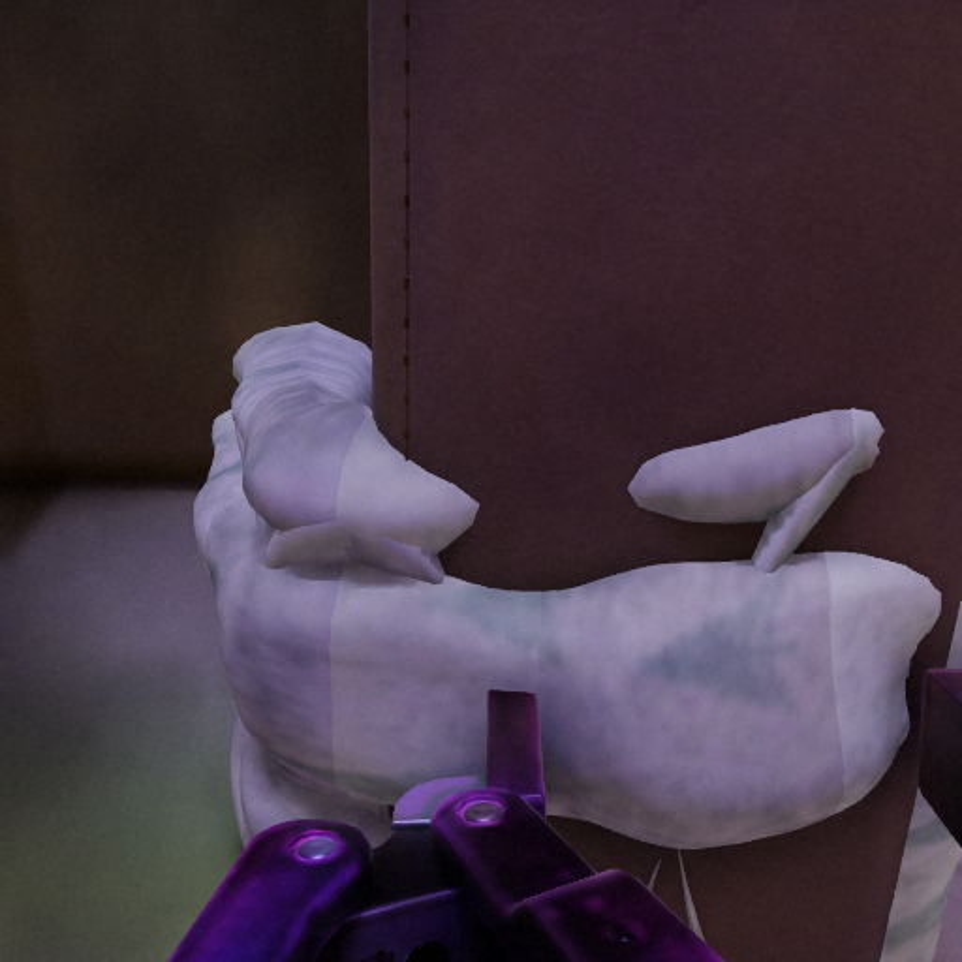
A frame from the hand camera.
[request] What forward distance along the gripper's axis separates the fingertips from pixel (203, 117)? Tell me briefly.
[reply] 22.8cm along the approach axis.
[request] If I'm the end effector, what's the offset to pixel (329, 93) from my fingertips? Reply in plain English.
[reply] 9.7cm to the left, 13.1cm up and 23.2cm forward in the hand's frame.
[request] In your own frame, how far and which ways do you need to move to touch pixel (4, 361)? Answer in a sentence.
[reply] You'd move 23.1cm to the left, 3.3cm up and 24.2cm forward.
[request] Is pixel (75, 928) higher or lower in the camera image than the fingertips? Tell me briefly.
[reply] Pixel (75, 928) is lower in the camera image.
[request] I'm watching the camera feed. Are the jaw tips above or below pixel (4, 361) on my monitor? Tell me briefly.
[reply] In the photo, the jaw tips are below pixel (4, 361).
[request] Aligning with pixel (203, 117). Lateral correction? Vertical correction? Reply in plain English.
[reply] 14.2cm to the left and 12.2cm up to line up with pixel (203, 117).
